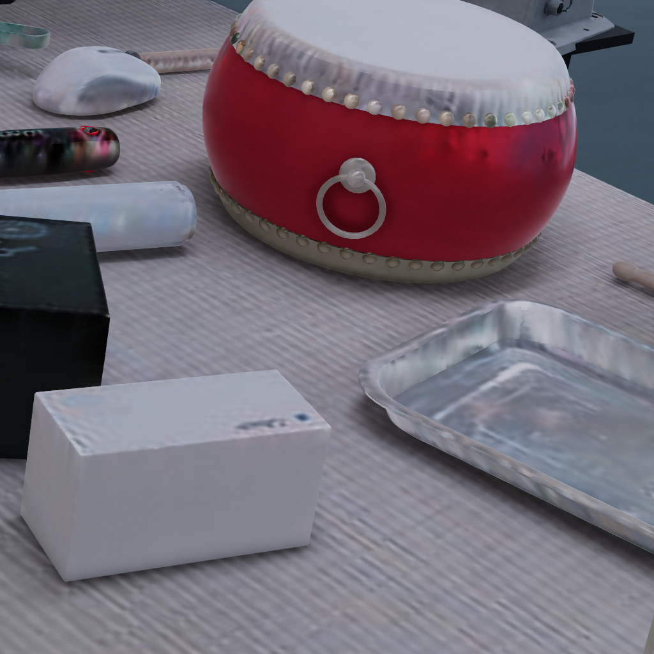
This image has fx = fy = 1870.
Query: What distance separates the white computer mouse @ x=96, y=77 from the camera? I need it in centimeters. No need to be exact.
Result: 130 cm
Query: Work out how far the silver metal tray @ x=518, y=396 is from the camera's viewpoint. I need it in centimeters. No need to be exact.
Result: 103 cm
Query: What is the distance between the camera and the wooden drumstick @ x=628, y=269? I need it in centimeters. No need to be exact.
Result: 120 cm
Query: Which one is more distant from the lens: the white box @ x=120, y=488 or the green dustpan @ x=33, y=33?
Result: the green dustpan
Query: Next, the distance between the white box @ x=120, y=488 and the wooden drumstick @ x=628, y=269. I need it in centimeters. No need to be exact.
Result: 50 cm
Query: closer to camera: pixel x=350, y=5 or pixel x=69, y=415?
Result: pixel x=69, y=415
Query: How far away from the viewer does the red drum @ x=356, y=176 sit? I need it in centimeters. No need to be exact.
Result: 108 cm
